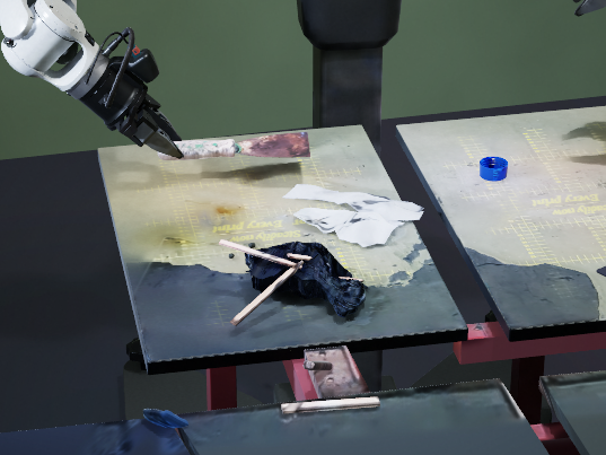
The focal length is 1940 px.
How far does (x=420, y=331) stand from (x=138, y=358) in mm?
1314

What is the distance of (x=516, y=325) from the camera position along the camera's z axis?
2.422 metres

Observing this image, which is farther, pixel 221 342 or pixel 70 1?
pixel 70 1

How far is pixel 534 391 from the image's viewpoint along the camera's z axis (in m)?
3.006

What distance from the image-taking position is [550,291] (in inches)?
98.21

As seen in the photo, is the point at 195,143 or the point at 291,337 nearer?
the point at 291,337

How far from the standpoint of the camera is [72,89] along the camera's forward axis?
2.661m

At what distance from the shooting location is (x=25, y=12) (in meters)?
2.610

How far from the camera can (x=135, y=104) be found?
8.768ft

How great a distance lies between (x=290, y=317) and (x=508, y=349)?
0.291 meters

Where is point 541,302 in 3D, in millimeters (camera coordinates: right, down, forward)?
(303, 95, 2472)

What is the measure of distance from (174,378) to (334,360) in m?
1.327

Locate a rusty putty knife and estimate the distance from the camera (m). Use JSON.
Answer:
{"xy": [194, 149], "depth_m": 2.731}

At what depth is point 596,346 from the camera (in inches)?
99.49

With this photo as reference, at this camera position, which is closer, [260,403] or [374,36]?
[374,36]

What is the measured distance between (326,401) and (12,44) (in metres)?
0.718

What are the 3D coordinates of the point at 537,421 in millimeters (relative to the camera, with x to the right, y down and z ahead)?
(367, 303, 3035)

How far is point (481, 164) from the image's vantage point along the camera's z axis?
9.138 feet
